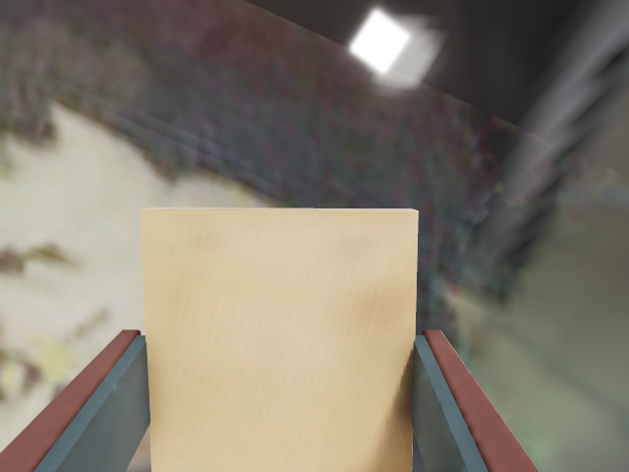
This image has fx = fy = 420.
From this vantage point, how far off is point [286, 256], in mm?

Estimated at 92 mm.

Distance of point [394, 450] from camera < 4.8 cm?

No.

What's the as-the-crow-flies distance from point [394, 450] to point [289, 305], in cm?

Estimated: 4.3 cm.

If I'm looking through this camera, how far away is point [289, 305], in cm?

Somewhere near 9.3 cm.

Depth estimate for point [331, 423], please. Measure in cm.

9.7 cm, roughly.

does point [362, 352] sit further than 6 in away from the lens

No.

